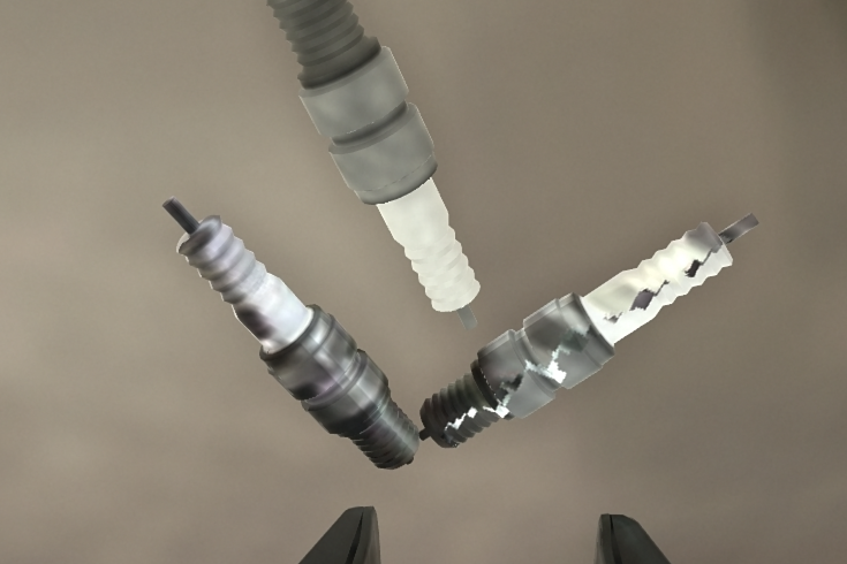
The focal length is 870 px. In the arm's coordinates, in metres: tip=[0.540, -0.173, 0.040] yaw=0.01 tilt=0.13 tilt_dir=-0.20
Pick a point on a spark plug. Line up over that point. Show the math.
Spark plug: pixel (387, 439)
Where the gripper would land: (434, 240)
Offset right in the image ≈ -0.011 m
Offset up in the image ≈ -0.049 m
Image right, in the arm's axes = (cos(yaw), sin(yaw)) = (cos(0.01), sin(0.01)) = (1.000, 0.010)
Image up, in the arm's axes = (-sin(yaw), cos(yaw)) = (-0.010, 1.000)
Move = offset right × image right + offset up × image up = -0.011 × (1.000, 0.010) + (-0.049) × (-0.010, 1.000) = (-0.011, -0.049) m
Goal = tip + move = (0.540, -0.173) + (-0.011, -0.049) = (0.529, -0.222) m
Length of the move = √((-0.011)² + (-0.049)²) = 0.050 m
Lined up before the move (within 0.02 m)? 0.050 ≥ 0.02, so no
